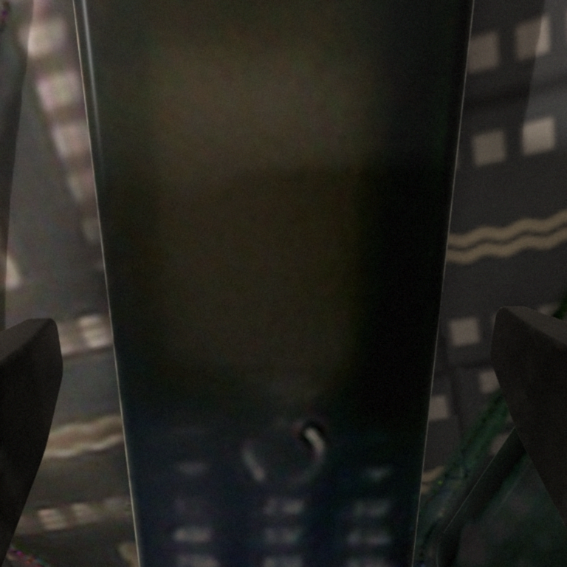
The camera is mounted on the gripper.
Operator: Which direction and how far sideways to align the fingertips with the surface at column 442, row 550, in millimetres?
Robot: right: 36
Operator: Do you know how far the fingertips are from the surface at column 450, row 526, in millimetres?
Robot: 67
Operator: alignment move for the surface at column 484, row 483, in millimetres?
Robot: right: 43, down: 40
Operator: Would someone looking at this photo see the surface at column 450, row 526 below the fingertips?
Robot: yes
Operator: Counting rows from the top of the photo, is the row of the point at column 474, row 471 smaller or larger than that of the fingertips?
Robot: larger
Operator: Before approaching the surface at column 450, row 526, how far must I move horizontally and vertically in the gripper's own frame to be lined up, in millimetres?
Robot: right: 38, down: 54
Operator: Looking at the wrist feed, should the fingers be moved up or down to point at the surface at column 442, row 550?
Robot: down
